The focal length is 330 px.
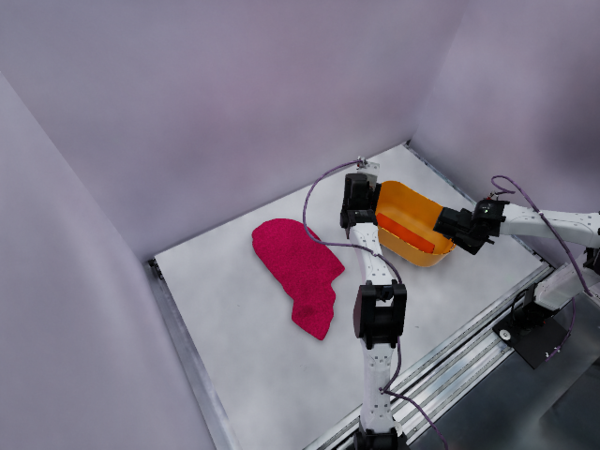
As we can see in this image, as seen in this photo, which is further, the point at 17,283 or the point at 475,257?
the point at 475,257

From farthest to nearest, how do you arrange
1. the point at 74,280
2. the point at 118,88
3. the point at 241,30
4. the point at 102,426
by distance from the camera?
the point at 241,30, the point at 118,88, the point at 74,280, the point at 102,426

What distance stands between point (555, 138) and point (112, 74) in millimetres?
1201

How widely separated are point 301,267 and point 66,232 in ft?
2.255

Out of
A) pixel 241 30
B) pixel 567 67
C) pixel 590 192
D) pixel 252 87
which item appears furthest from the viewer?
pixel 590 192

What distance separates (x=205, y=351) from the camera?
0.916 m

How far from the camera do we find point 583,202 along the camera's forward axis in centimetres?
101.2

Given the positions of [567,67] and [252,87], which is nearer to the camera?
[252,87]

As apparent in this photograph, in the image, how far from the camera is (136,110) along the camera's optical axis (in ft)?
2.330

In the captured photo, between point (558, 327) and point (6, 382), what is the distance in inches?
49.65

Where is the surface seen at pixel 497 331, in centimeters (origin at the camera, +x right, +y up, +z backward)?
(58.4, -31.5, -97.0)

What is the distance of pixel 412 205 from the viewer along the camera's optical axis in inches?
46.50

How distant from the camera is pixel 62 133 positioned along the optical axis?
66.2cm

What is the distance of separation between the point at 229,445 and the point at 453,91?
1351 mm

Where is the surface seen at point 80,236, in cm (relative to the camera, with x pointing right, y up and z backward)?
(-35.7, -1.9, -53.3)

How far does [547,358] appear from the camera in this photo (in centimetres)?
93.3

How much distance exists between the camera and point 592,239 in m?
0.670

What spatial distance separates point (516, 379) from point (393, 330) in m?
0.520

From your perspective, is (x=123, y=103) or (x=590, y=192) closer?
(x=123, y=103)

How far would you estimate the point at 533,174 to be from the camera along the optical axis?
1104mm

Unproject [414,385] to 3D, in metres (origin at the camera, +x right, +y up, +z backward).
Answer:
(0.310, -0.434, -0.886)

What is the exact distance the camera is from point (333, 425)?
0.824 m

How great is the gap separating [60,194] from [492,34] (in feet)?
4.062
